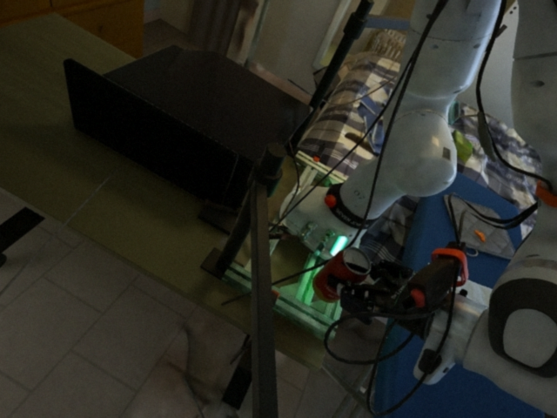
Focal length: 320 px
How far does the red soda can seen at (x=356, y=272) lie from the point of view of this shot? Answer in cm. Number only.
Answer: 53
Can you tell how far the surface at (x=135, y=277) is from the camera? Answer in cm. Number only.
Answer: 145
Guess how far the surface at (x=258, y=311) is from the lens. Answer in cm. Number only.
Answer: 36
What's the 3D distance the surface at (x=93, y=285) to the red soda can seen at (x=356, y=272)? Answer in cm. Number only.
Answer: 126
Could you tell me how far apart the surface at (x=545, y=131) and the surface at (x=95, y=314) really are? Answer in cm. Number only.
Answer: 150
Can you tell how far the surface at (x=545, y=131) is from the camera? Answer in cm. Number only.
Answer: 28
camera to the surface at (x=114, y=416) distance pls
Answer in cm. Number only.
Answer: 114
